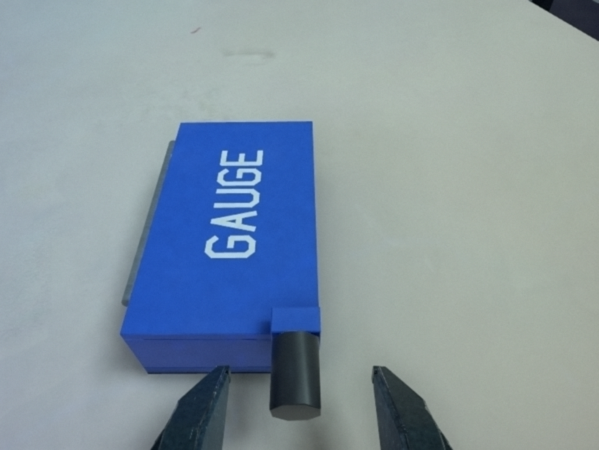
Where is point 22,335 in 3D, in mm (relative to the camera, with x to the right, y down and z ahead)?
(-105, 42, 164)

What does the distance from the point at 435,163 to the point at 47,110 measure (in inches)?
8.85

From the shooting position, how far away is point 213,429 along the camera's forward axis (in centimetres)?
10.0

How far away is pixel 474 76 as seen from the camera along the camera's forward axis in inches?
10.89

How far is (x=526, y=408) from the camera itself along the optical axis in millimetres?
145

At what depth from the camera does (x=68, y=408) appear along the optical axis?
5.78 inches

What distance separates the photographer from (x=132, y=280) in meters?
0.143

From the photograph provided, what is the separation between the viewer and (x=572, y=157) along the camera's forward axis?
0.740 feet

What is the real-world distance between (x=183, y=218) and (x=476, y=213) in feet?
0.431

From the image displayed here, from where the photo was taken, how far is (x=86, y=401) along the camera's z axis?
148 mm

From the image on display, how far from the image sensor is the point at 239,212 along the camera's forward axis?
16.1cm

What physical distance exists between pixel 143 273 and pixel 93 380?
44 millimetres

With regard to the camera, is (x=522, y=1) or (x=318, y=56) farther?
(x=522, y=1)

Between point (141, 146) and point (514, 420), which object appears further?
point (141, 146)

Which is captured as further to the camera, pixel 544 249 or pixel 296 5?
pixel 296 5

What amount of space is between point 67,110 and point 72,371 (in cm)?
16.8

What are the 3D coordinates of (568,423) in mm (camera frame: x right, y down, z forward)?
(88, 65, 142)
